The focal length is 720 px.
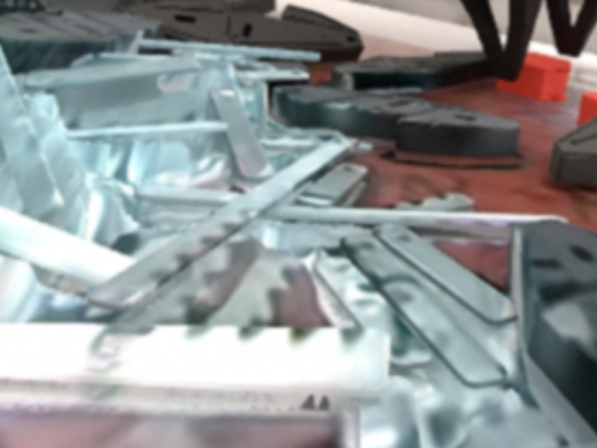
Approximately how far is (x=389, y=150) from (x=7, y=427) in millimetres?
188

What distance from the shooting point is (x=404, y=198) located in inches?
9.45

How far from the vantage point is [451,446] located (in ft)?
0.42

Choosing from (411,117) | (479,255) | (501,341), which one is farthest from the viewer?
(411,117)

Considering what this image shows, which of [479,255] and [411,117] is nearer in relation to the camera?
[479,255]

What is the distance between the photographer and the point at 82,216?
0.648 feet

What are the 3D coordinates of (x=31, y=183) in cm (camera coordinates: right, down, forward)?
(-7.0, -1.0, 20.0)

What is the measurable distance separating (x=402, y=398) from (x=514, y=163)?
0.16 m

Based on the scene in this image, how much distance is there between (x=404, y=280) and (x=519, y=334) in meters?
0.03

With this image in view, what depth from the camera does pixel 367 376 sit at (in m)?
0.14

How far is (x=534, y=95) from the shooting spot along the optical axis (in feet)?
1.19

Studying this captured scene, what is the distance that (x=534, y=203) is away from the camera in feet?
0.78

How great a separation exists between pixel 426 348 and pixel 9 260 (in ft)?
0.33

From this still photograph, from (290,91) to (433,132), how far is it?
75 mm

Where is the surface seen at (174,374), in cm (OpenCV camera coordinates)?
(-2.4, 2.9, 13.9)

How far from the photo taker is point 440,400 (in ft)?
0.46

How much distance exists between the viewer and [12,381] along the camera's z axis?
14.8cm

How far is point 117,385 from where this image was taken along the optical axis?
0.14 meters

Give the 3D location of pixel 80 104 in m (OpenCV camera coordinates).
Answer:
(-0.076, -0.042, 0.265)

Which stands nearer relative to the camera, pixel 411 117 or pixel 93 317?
pixel 93 317

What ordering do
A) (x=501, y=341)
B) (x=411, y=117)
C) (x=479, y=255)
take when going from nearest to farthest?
(x=501, y=341) < (x=479, y=255) < (x=411, y=117)

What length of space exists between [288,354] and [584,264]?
3.00 inches
